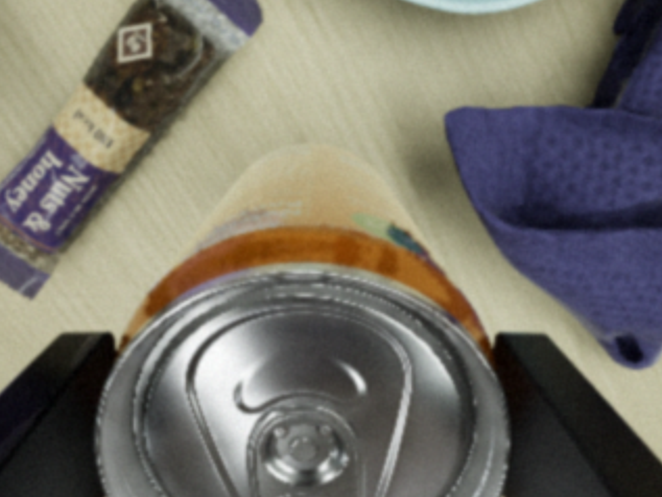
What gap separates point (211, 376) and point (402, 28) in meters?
0.167

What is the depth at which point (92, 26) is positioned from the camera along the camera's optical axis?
0.177 meters

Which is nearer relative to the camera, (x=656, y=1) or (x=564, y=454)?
(x=564, y=454)

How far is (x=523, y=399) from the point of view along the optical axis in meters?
0.059

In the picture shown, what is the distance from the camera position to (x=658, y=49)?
154 millimetres

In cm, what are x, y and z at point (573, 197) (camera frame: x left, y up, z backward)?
(-8.1, 1.8, -15.9)

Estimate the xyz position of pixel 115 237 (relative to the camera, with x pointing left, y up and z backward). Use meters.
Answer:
(0.097, 0.006, -0.205)

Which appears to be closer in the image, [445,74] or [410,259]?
[410,259]

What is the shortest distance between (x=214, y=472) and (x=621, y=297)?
6.10 inches

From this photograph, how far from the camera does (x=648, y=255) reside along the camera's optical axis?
158 mm

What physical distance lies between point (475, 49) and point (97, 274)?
192 mm

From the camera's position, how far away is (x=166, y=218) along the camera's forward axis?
8.01 inches

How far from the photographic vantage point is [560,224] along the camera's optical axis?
0.545ft

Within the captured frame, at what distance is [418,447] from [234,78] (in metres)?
0.164

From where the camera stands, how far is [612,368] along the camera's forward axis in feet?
0.787

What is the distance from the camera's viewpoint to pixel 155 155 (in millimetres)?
194

